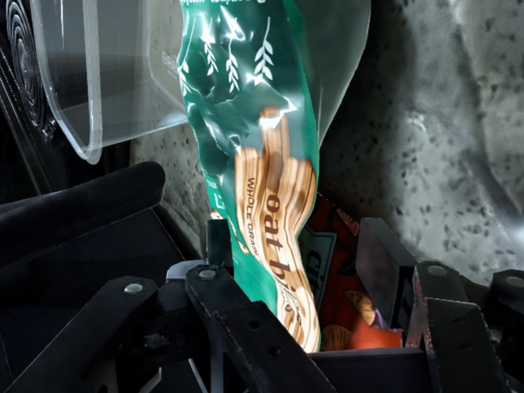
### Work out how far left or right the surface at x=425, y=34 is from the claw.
50 mm to the right.

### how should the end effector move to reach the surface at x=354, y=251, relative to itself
35 mm to the right; 23 mm down; 33 mm forward.

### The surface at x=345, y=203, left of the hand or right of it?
Right.

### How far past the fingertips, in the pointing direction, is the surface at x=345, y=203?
54 mm.

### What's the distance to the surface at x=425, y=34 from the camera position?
172 mm.

